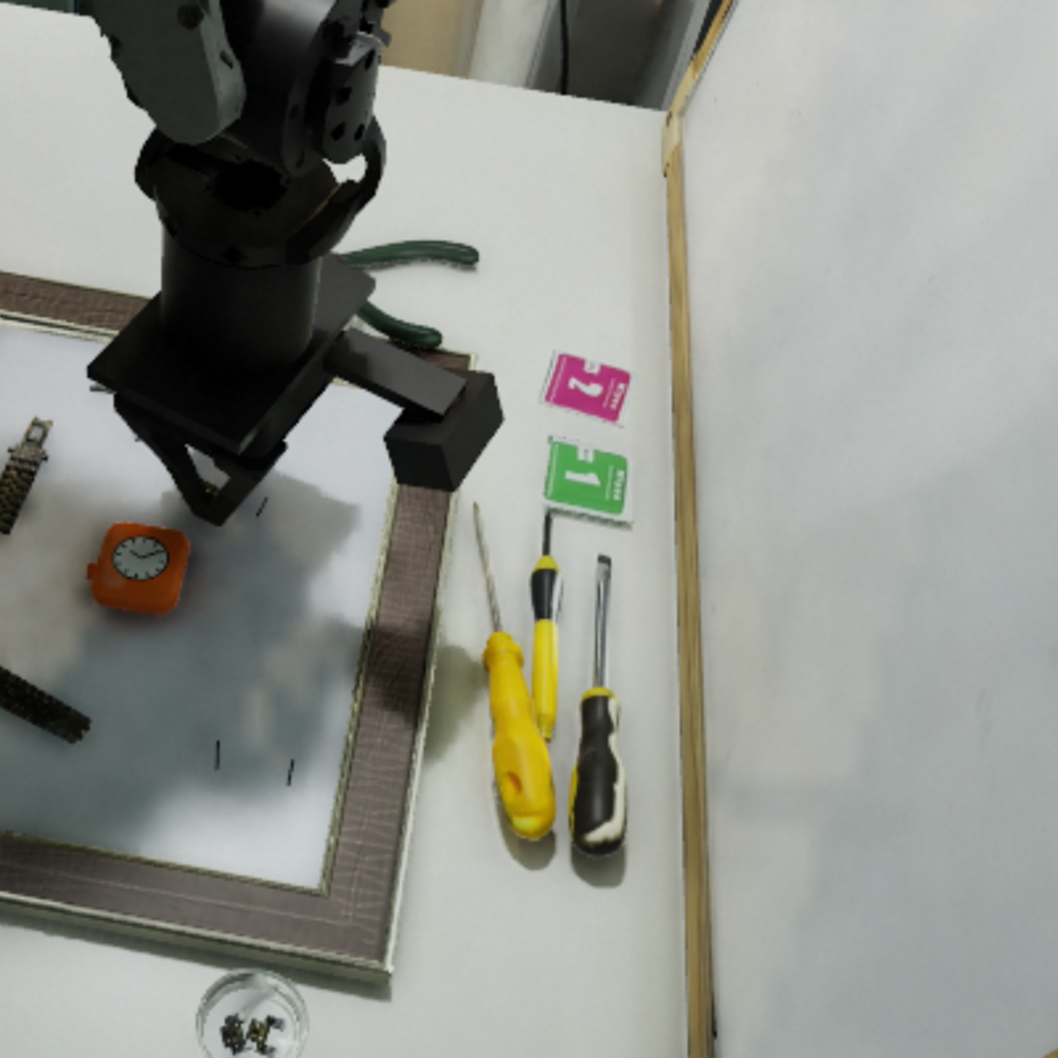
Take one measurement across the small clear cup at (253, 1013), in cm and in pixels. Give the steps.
Physical size ≈ 3.6 cm
Opposite edges: (199, 1013), (306, 1013)
Apparent size = 306 - 199 = 107 px
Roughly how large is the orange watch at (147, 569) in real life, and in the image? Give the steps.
Physical size ≈ 3.6 cm
Opposite edges: (97, 561), (184, 575)
Apparent size = sqrt((184 - 97)^2 + (575 - 561)^2) = 88 px
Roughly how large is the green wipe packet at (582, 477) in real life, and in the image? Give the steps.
Physical size ≈ 3.9 cm
Opposite edges: (547, 471), (631, 487)
Apparent size = sqrt((631 - 547)^2 + (487 - 471)^2) = 86 px
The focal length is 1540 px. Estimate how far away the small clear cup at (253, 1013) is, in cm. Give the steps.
Distance from the camera = focal length * physical size / apparent size = 1540 * 3.6 / 107 = 51.8 cm
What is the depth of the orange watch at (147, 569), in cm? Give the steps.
Distance from the camera = focal length * physical size / apparent size = 1540 * 3.6 / 88 = 63.0 cm
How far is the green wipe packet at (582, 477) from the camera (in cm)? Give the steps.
Distance from the camera = focal length * physical size / apparent size = 1540 * 3.9 / 86 = 69.8 cm
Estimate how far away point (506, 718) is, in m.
0.597
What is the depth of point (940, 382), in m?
0.468
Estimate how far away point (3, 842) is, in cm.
55.2
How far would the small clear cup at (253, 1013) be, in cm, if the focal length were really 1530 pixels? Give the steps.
Distance from the camera = focal length * physical size / apparent size = 1530 * 3.6 / 107 = 51.5 cm
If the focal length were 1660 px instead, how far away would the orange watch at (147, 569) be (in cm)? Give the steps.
Distance from the camera = focal length * physical size / apparent size = 1660 * 3.6 / 88 = 67.9 cm
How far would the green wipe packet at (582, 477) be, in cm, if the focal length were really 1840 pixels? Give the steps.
Distance from the camera = focal length * physical size / apparent size = 1840 * 3.9 / 86 = 83.4 cm
